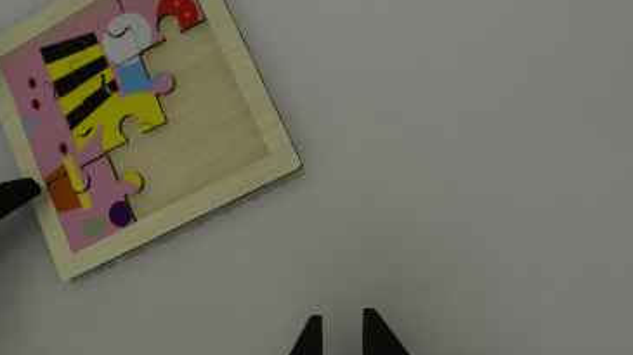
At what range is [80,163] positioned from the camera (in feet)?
0.52

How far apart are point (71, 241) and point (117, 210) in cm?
2.3

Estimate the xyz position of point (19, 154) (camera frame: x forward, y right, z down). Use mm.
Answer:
(162, -123, -9)

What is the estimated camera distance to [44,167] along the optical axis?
0.16 m

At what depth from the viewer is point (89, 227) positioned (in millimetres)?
155

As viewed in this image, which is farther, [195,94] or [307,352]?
[195,94]

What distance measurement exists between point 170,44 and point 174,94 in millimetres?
21

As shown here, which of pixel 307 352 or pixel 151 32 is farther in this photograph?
pixel 151 32

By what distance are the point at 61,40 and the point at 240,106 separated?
0.269 feet

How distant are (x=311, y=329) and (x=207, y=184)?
0.08 metres

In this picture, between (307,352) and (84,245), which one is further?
(84,245)

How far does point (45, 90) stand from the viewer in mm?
162

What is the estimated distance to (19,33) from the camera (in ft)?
0.54

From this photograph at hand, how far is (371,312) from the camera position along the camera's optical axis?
0.10m

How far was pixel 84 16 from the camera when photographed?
0.16m

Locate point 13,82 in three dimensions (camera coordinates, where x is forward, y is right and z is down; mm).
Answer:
(164, -127, -40)

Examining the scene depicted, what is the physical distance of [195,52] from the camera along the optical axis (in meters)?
0.15
